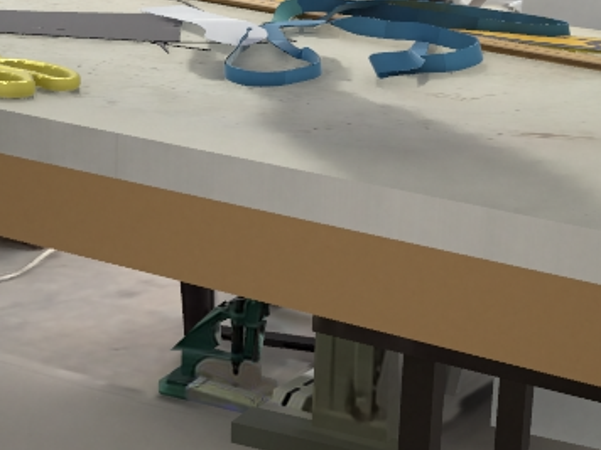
| more distant of the green press seen at (210, 369) / the yellow handled scissors seen at (12, 76) | the green press |
| the blue tape measure seen at (395, 16) depth estimate | 1428 mm |
| the long wooden ruler seen at (502, 48) depth from viewpoint | 1338 mm |
| distance the blue tape measure seen at (395, 16) to the dark fabric strip seen at (117, 31) | 242 mm |
| Euclidean the point at (164, 107)–the yellow handled scissors seen at (12, 76) | 112 mm |
| the point at (269, 123) camera depth | 1088 mm |
| the dark fabric strip seen at (117, 31) vs the point at (588, 245) closest | the point at (588, 245) |
